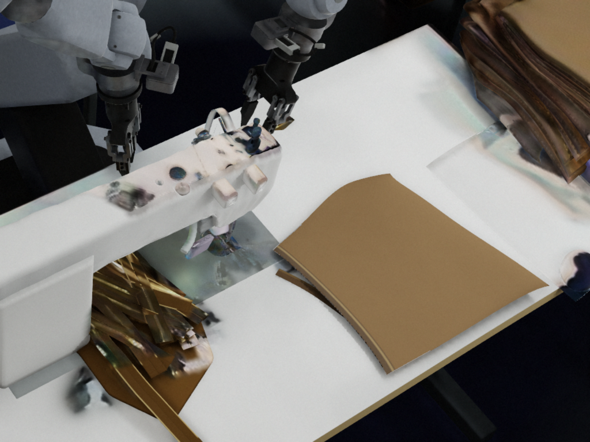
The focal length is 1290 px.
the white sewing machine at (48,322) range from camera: 184cm
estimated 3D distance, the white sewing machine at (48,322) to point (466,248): 72cm
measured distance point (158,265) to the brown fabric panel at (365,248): 34cm
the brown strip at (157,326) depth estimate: 197cm
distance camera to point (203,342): 199cm
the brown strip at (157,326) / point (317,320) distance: 26cm
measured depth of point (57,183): 251cm
